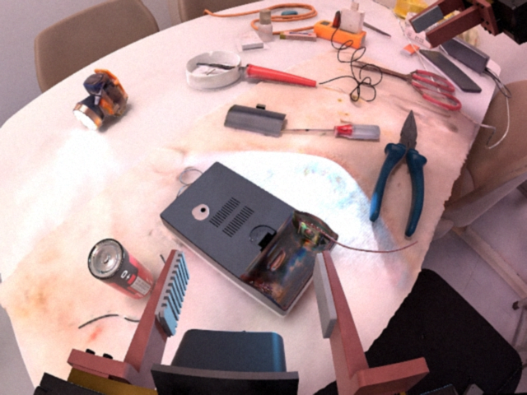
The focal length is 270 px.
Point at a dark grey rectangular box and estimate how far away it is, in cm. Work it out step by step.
Location: (249, 230)
Edges: (218, 271), (274, 195)
Size in the image = sqrt((274 - 218)**2 + (271 - 195)**2) = 94 px
True size ~ 7.5 cm
Distance from the camera = focal length * true size / size in the image = 270 * 7.5 / 94 = 21.5 cm
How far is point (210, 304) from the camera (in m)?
0.201
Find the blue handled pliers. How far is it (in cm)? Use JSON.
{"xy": [396, 155], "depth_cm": 26.5}
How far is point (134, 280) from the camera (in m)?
0.178
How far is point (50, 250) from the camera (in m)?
0.222
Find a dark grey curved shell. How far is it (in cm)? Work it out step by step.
Location: (252, 123)
Edges: (226, 114), (283, 123)
Size in the image = sqrt((283 - 226)**2 + (123 - 114)**2) = 58 px
True size ~ 6.9 cm
Distance from the camera = focal length * true size / size in the image = 270 * 6.9 / 58 = 32.1 cm
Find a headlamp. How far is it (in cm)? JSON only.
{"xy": [100, 105], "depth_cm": 30.4}
